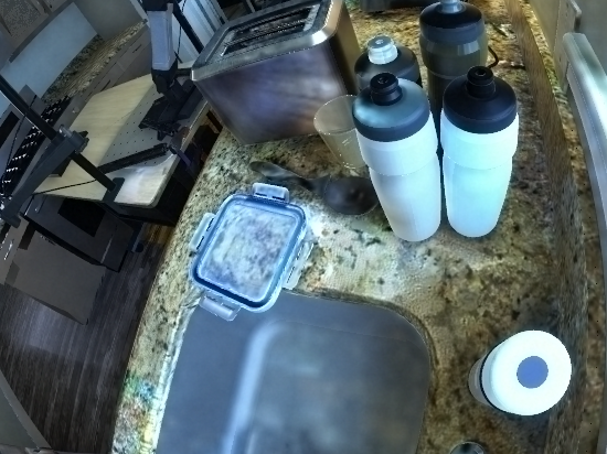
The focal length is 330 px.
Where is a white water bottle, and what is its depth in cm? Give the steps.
Pixel: (404, 200)
Edges: (374, 187), (440, 173)
Apparent size = sqrt((440 - 374)^2 + (187 - 173)^2) = 67 px
Real size: about 7.0 cm
Distance = focal length * real size / apparent size = 330 * 7.0 / 67 = 34.5 cm
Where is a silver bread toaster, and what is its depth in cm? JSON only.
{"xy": [267, 86], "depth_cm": 47.3}
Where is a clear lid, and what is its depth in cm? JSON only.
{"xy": [246, 278], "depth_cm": 46.6}
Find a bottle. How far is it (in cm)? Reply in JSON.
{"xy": [485, 175], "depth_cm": 29.7}
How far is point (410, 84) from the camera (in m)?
0.273
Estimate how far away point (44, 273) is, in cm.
129.2
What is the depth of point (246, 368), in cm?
62.5
